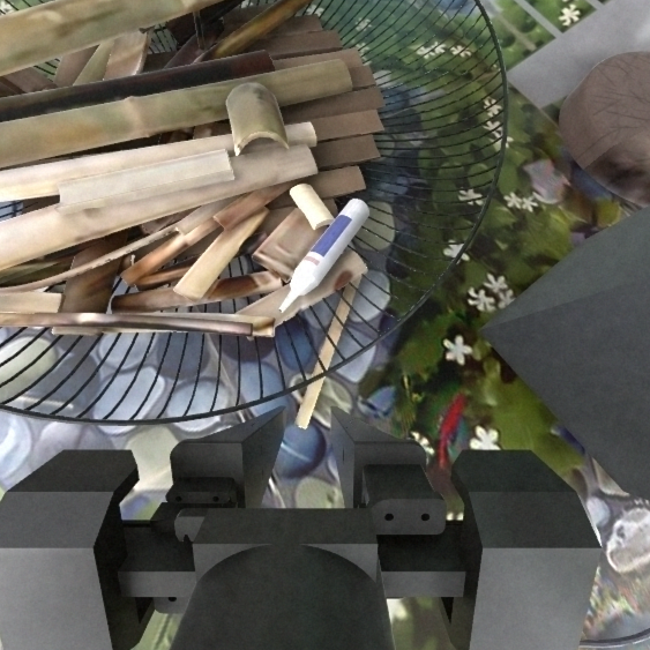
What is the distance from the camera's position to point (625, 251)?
141 millimetres

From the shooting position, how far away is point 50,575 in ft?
0.260

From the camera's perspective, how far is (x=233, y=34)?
0.215 meters

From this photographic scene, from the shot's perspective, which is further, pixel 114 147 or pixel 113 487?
pixel 114 147

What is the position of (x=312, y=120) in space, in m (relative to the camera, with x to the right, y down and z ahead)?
(-0.011, -0.179, 0.215)

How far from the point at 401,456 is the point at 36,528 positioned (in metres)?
0.117

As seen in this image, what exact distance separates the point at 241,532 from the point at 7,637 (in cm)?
8.4

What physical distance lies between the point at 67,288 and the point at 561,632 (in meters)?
0.271

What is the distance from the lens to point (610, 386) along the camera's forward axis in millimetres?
146

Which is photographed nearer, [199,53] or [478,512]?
[478,512]

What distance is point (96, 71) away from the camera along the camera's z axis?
20.1 cm

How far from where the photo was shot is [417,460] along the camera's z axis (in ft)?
0.354

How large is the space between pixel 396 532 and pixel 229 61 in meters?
0.323

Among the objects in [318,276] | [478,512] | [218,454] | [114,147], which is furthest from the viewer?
[114,147]

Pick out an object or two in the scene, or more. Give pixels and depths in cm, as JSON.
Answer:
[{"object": "white tube", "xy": [315, 274], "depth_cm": 16.2}, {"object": "black wire basket", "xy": [105, 420], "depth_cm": 13.1}, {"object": "wide green bamboo strip", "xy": [167, 117], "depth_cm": 18.4}]

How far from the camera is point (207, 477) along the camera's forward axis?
109 mm

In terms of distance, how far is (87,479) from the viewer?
0.088 m

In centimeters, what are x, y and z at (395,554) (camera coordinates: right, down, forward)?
(2.3, 7.5, 9.2)
